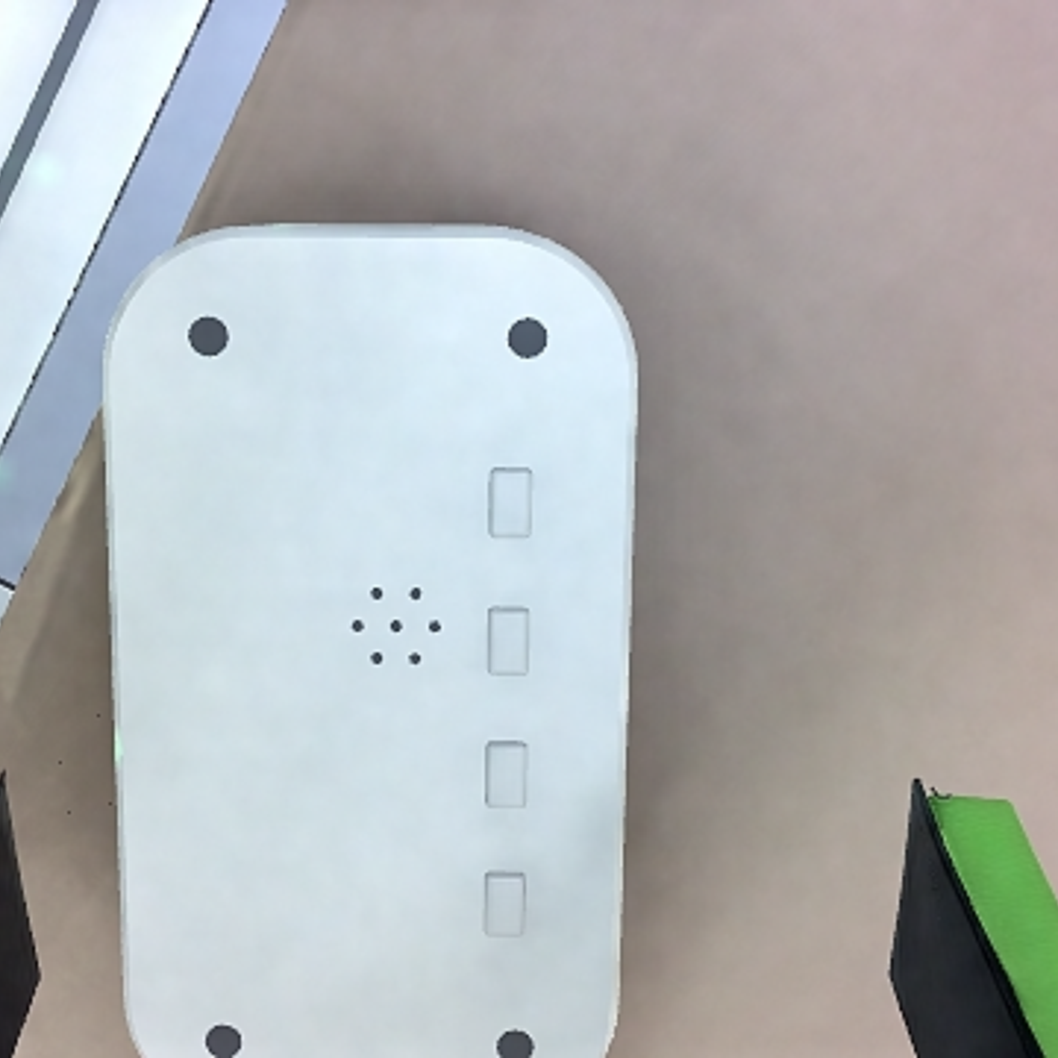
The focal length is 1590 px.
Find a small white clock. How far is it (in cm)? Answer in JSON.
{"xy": [298, 865], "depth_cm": 23.4}
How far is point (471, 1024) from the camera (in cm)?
23.8
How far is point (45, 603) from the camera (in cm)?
27.5
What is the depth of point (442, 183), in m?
0.259
